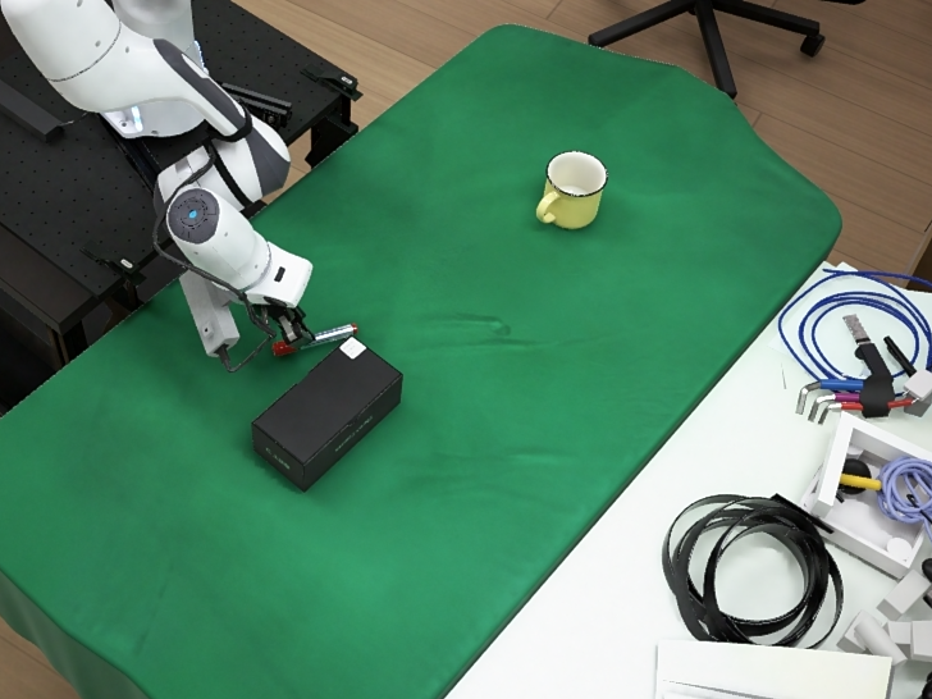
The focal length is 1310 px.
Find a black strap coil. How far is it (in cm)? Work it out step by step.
Position in the image: (779, 520)
Endpoints: (663, 571), (839, 571)
Apparent span = 839 - 663 = 176 px
Actual span ≈ 22.7 cm
Depth = focal length × actual span / apparent span = 1310 × 22.7 / 176 = 169.0 cm
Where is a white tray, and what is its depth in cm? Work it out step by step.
Position in the image: (883, 537)
Endpoints: (875, 565), (929, 452)
Apparent span = √((929 - 875)² + (565 - 452)²) = 125 px
Actual span ≈ 17.7 cm
Depth = focal length × actual span / apparent span = 1310 × 17.7 / 125 = 185.5 cm
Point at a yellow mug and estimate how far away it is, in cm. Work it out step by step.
Position in the image: (575, 181)
Endpoints: (562, 227), (582, 152)
Apparent span = √((582 - 562)² + (227 - 152)²) = 78 px
Actual span ≈ 12.1 cm
Depth = focal length × actual span / apparent span = 1310 × 12.1 / 78 = 203.2 cm
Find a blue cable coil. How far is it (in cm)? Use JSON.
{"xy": [814, 343], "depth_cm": 197.1}
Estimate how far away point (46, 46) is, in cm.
147.0
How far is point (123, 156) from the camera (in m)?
2.073
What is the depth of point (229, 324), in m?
1.738
